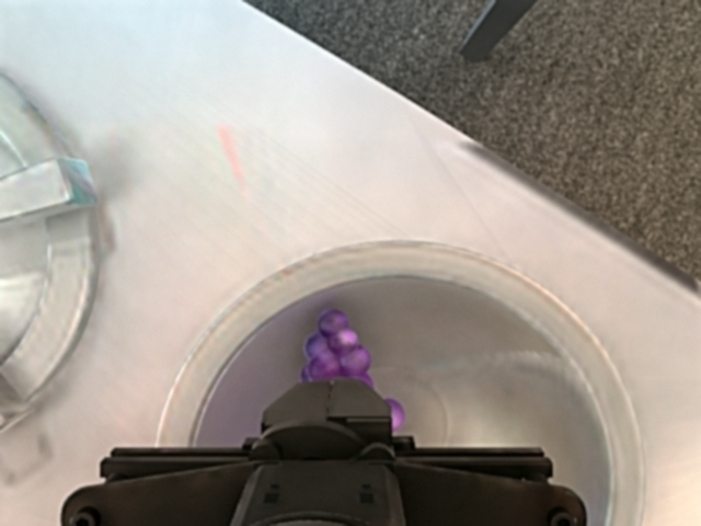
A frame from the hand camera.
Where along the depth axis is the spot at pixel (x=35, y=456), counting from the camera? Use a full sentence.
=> From the viewpoint of this photo, the spot at pixel (x=35, y=456) is 0.224m away.
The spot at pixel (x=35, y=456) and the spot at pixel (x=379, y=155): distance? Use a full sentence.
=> From the spot at pixel (x=35, y=456) to the spot at pixel (x=379, y=155) it is 0.149m.
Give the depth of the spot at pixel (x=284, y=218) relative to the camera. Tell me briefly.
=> The depth at the spot at pixel (x=284, y=218) is 0.219m.
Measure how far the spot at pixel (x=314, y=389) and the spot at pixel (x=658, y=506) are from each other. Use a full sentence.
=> The vector from the spot at pixel (x=314, y=389) to the spot at pixel (x=658, y=506) has a length of 0.128m.
